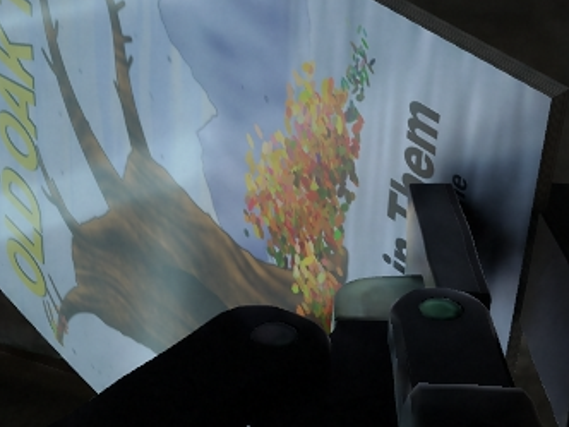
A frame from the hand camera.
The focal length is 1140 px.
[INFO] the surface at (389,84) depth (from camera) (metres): 0.169
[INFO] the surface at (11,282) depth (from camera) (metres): 0.324
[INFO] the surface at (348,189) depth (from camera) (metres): 0.188
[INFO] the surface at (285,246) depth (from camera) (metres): 0.210
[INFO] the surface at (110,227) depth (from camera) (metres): 0.263
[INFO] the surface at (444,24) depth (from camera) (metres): 0.159
